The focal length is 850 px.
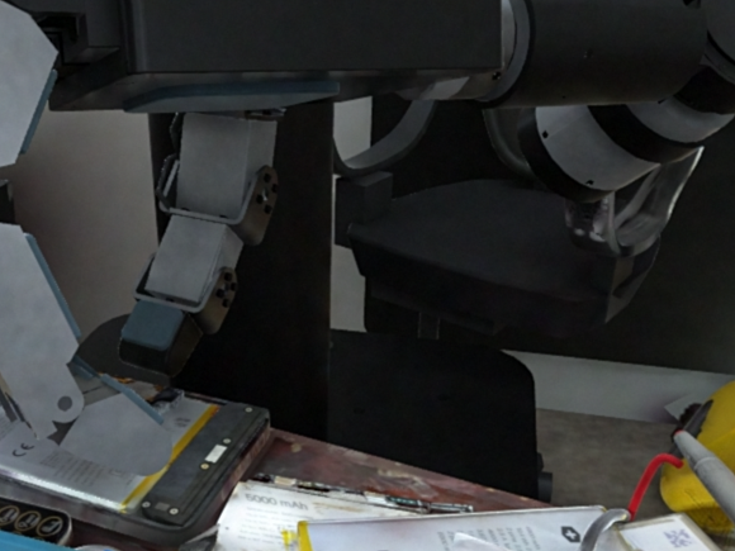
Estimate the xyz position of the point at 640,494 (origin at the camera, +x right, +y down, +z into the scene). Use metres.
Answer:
(0.106, 0.087, 0.351)

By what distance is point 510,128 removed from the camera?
136.4cm

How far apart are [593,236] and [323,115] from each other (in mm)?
380

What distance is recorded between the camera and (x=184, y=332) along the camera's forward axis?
33.0 centimetres

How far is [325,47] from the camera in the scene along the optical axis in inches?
9.27

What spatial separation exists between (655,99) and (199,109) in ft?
0.64

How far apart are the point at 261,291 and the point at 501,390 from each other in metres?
0.40

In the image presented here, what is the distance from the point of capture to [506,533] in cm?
25.8

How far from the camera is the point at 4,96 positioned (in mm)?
195

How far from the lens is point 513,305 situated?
42.11 inches

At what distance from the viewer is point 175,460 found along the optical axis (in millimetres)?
283

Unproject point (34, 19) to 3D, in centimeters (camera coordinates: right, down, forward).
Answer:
(-8.4, -6.5, 20.6)

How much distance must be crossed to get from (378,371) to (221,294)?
70.4cm

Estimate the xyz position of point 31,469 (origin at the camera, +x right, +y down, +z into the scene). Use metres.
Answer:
(-0.115, 0.066, 0.275)

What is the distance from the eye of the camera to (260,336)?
2.352 ft

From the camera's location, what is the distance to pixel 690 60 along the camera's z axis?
1.169 ft

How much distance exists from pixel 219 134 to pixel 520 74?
4.66 inches
